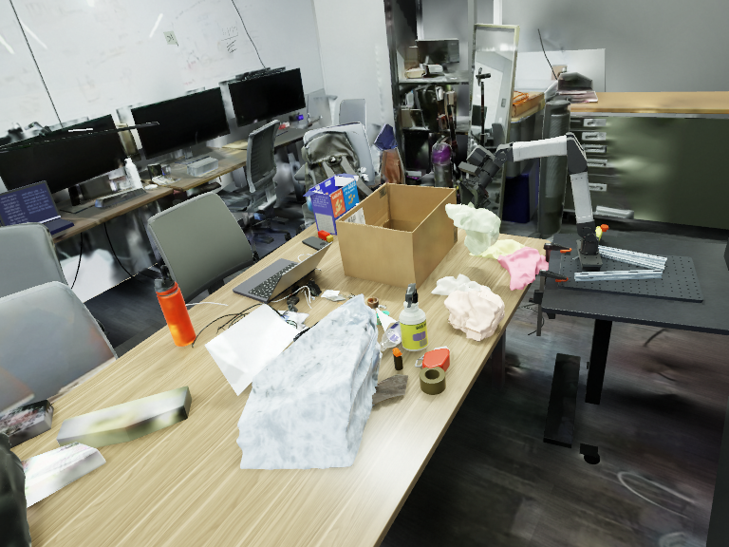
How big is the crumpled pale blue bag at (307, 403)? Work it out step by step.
Actual size ≈ 49.1 cm
Edge pixels: (288, 469), (338, 306)
Apparent size = √((338 - 288)² + (469 - 306)²) = 170 px
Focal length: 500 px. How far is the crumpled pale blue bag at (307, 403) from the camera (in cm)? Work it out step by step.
Depth = focal length × actual size / apparent size = 500 × 49.1 / 170 = 144.4 cm
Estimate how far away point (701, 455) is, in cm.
199.4
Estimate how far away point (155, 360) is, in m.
1.834
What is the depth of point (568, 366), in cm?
237.8
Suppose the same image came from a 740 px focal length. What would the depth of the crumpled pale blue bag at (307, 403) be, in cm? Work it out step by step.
Depth = focal length × actual size / apparent size = 740 × 49.1 / 170 = 213.7 cm
